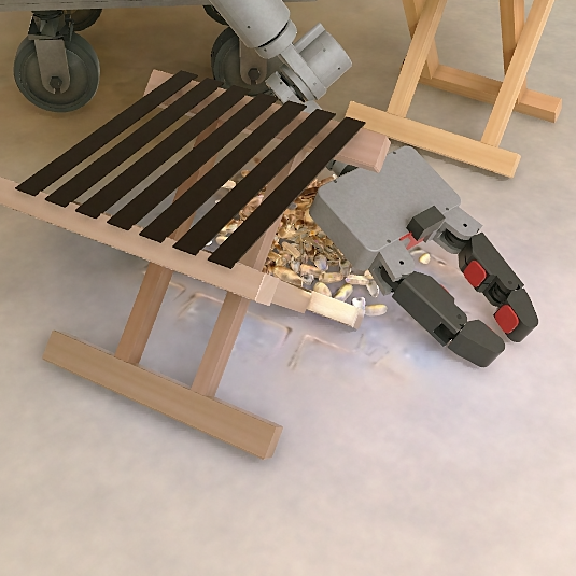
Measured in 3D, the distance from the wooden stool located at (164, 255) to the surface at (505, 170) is 74.0 centimeters.
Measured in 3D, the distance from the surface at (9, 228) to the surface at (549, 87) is 102.0 centimeters.
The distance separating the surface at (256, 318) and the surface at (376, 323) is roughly 15.4 centimeters.
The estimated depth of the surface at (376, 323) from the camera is 105.6 centimeters.
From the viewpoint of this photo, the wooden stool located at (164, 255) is 73.1 centimeters away.
